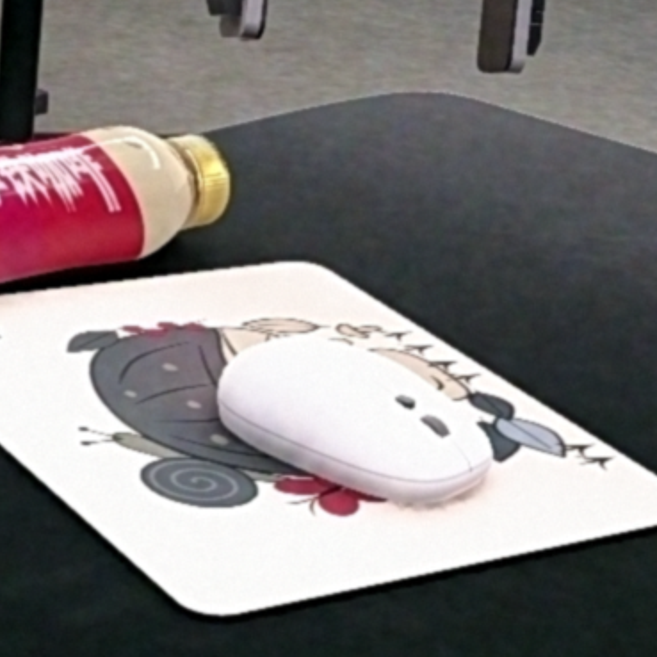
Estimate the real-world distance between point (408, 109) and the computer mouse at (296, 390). 48.7 cm
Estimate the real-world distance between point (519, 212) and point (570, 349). 17.6 cm
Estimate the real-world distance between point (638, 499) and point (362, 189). 34.6 cm
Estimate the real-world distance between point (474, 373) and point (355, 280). 11.0 cm
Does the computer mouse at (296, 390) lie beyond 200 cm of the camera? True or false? False
